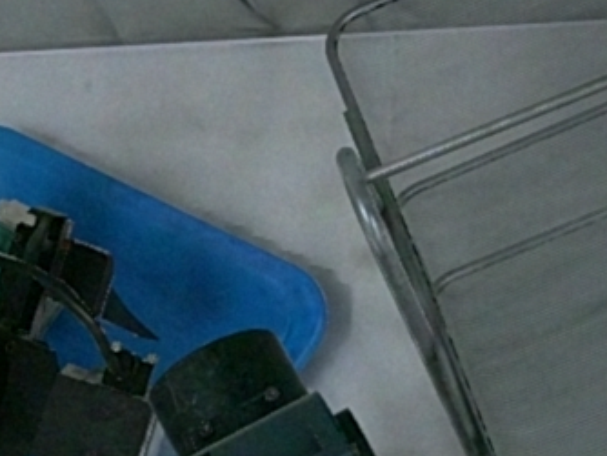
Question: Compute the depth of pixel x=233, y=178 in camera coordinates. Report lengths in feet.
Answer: Approx. 5.1 ft

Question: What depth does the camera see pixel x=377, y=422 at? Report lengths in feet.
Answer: Approx. 4.8 ft

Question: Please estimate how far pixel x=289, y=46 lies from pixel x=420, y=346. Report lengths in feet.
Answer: Approx. 1.3 ft

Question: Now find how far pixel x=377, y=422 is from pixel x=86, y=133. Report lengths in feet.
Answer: Approx. 0.8 ft

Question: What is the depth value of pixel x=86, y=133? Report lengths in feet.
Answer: Approx. 5.2 ft

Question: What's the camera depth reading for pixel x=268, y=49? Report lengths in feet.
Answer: Approx. 5.2 ft

